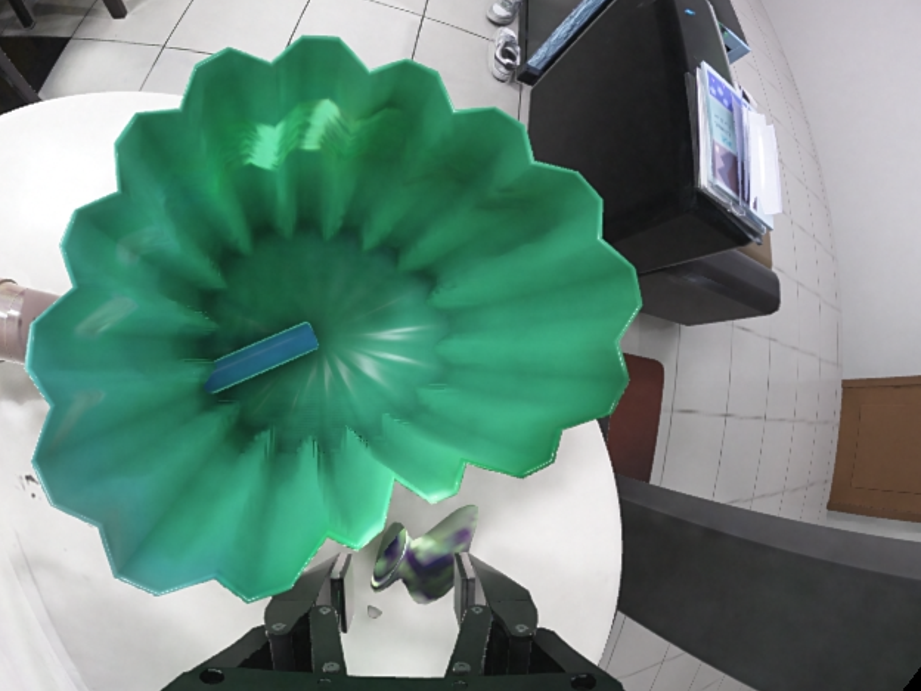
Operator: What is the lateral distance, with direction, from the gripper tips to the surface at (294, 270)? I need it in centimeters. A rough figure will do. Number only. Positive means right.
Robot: -5
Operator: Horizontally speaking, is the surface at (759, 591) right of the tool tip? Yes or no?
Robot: yes
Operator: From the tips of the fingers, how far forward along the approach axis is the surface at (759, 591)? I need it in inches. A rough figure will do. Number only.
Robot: 5
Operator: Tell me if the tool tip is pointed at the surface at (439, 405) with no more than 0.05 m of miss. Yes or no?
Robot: no
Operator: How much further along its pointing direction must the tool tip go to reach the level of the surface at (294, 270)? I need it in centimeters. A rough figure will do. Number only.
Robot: 2
